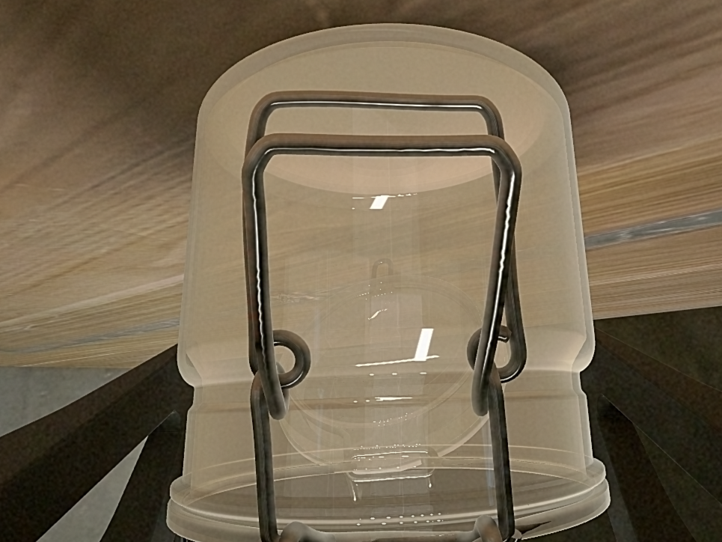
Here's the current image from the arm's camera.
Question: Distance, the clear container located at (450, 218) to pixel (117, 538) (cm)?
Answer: 7.7

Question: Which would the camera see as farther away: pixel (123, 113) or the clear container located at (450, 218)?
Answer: pixel (123, 113)

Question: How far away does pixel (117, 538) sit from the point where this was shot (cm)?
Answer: 9.7

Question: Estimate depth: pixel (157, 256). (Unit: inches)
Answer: 8.9

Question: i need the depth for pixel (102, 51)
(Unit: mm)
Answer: 93

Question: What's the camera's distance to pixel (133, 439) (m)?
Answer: 0.090

